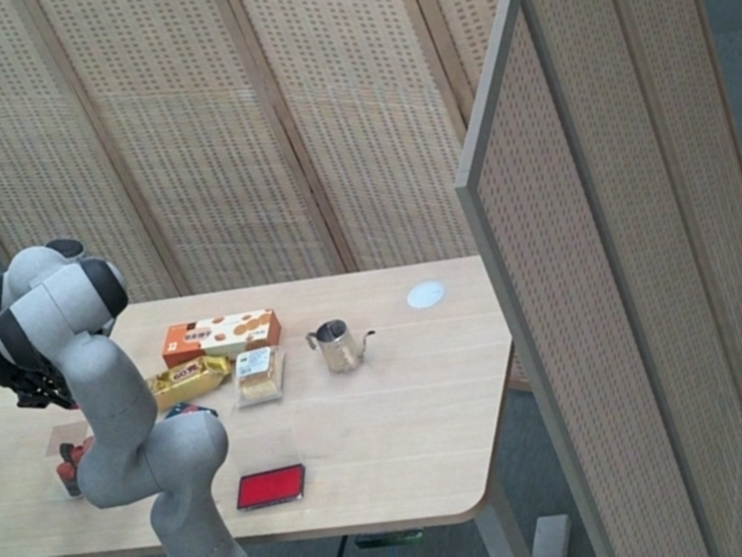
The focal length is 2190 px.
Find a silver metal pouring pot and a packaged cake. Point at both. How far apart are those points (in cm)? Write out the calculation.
Silver metal pouring pot: at (337, 358), depth ≈ 418.8 cm
Packaged cake: at (257, 373), depth ≈ 421.0 cm
Difference in the image plane ≈ 15.8 cm
Depth difference = 421.0 − 418.8 = 2.2 cm
Straight-line distance = √(difference in the image plane² + depth difference²) = √(15.8² + 2.2²) = 16.0 cm
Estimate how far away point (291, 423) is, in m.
4.143
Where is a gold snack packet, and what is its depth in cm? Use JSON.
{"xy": [197, 378], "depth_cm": 426.5}
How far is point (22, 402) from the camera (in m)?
4.052
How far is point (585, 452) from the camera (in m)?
3.254
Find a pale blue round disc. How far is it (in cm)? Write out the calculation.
Pixel: (425, 291)
Edges: (407, 301), (444, 288)
Size in pixels = √((444 − 407)² + (301 − 288)²) = 39 px
Real size ≈ 7.8 cm
Depth = focal length × real size / size in pixels = 2190 × 7.8 / 39 = 438.0 cm
